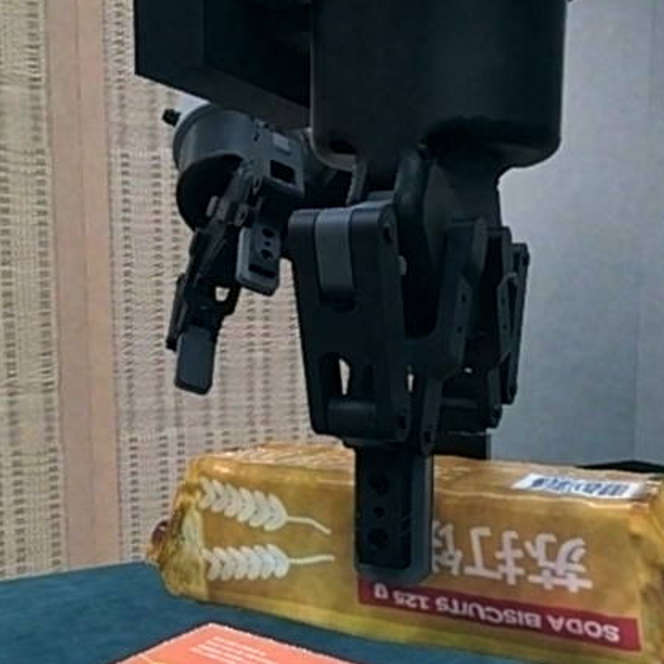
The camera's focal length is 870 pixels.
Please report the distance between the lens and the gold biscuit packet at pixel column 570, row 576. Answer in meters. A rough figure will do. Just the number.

0.23

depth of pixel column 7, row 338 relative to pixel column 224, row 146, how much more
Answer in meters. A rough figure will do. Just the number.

0.50

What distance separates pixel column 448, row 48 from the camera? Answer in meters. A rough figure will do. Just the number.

0.23

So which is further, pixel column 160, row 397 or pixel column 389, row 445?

pixel column 160, row 397

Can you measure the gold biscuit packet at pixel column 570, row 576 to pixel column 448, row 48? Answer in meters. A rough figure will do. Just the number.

0.14

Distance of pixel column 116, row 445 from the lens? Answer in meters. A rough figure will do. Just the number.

1.11

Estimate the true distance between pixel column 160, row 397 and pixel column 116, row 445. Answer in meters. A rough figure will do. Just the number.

0.08

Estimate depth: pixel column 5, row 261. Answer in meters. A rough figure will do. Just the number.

1.03

